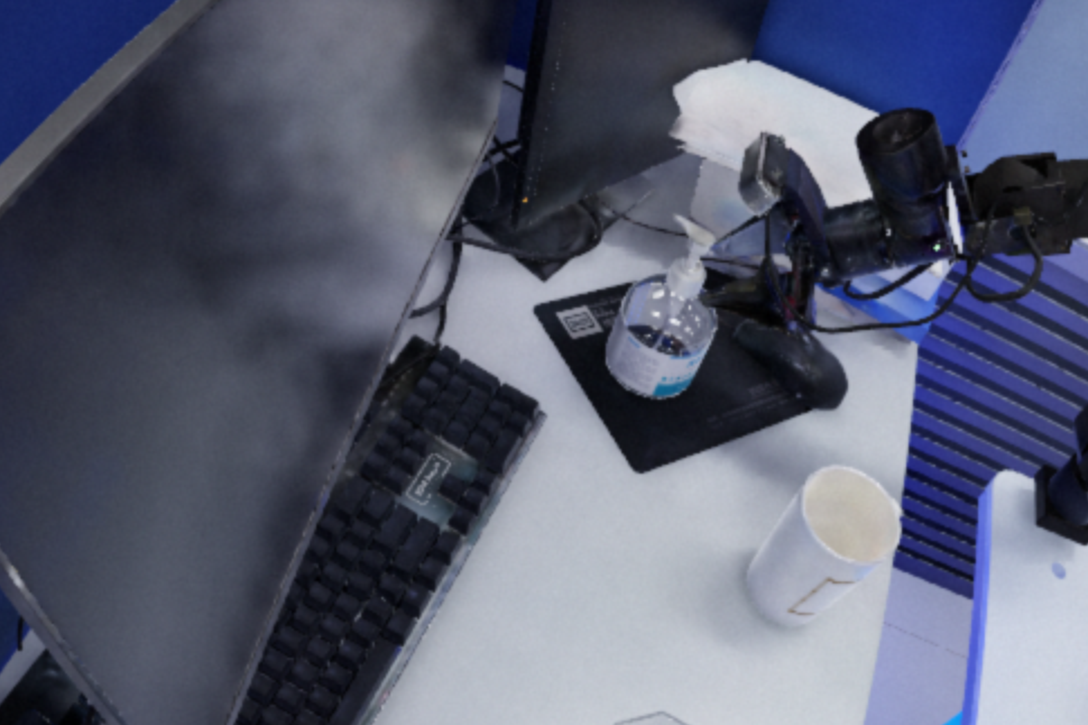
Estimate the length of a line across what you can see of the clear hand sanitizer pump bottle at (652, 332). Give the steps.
Physical span ≈ 8.3 cm
Opposite edges: (616, 316), (702, 356)
Apparent span = √((702 - 616)² + (356 - 316)²) = 95 px
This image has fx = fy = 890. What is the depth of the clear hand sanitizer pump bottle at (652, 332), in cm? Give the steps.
Depth = focal length × physical span / apparent span = 890 × 8.3 / 95 = 77.8 cm
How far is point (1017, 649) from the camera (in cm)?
69.3
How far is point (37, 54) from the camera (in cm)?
36.5
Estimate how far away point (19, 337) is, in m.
0.167
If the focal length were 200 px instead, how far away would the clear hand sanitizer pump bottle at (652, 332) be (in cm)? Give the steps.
Depth = focal length × physical span / apparent span = 200 × 8.3 / 95 = 17.5 cm
